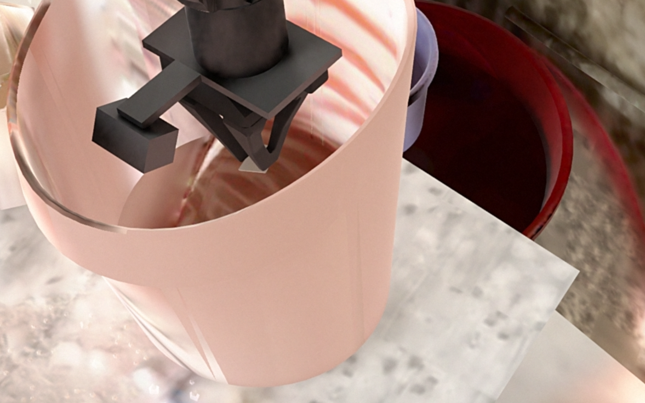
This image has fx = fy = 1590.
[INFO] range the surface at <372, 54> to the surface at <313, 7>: 5.0cm
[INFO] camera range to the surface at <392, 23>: 96.9cm
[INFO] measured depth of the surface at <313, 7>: 101.3cm
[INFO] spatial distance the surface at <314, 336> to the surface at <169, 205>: 14.1cm
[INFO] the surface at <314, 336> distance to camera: 97.8cm
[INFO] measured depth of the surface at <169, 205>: 104.3cm
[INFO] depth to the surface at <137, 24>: 100.4cm
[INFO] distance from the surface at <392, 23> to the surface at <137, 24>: 16.3cm
